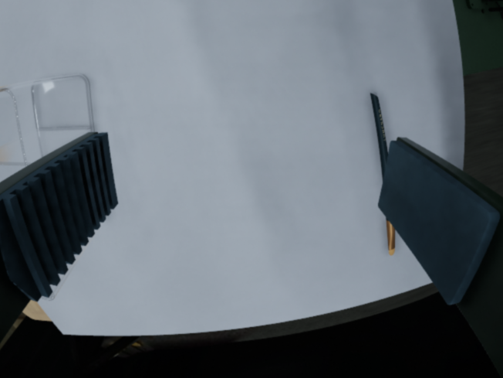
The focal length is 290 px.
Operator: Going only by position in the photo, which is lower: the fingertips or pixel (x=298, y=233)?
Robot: Pixel (x=298, y=233)
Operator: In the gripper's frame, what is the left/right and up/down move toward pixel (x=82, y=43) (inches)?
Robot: Left 4.8 inches; up 2.0 inches
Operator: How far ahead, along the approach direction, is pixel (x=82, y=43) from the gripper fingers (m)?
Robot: 0.121 meters
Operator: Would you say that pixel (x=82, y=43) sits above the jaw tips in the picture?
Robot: Yes
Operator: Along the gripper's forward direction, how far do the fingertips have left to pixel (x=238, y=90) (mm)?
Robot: 122 millimeters
